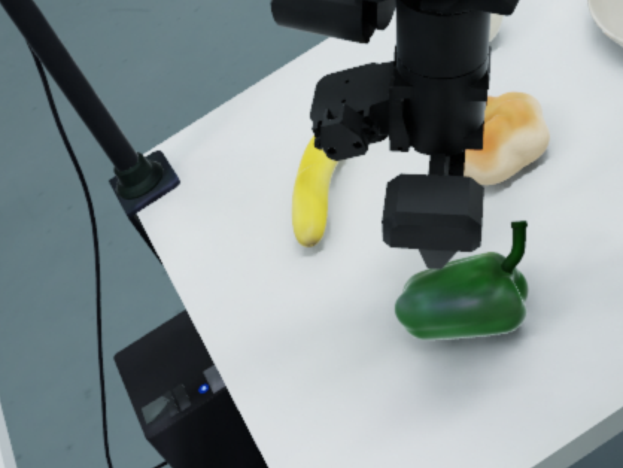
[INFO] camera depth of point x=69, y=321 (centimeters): 221.4
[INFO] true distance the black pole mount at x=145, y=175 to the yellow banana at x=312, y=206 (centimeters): 23.1
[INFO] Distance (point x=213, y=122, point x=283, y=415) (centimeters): 42.4
